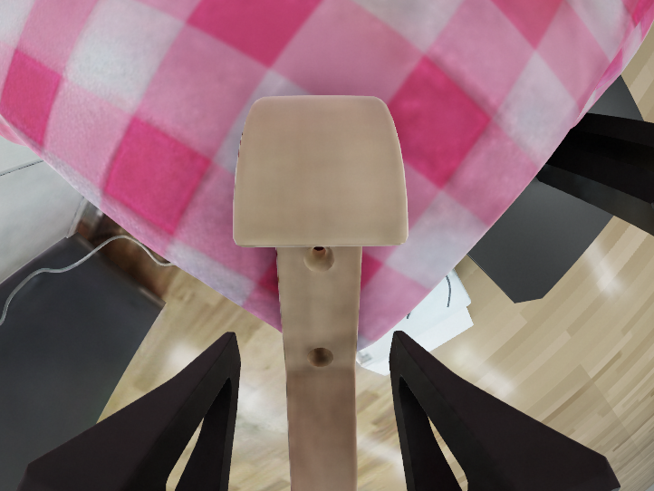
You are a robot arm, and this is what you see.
**Depth estimate for pixel 258,472, please. In cm, please.**
139.3 centimetres

**Looking at this photo, what's the depth of pixel 548,226, in cm?**
68.3 centimetres

**Determine whether pixel 227,56 or pixel 264,332 is closer to the camera.**
pixel 227,56

**From the camera, how far is pixel 259,418, in cm?**
122.7 centimetres

**Checking: how far is pixel 408,175 from my camera right now, in cm?**
10.1 centimetres

**i need the depth for pixel 61,38
In cm, please.**
7.7 centimetres

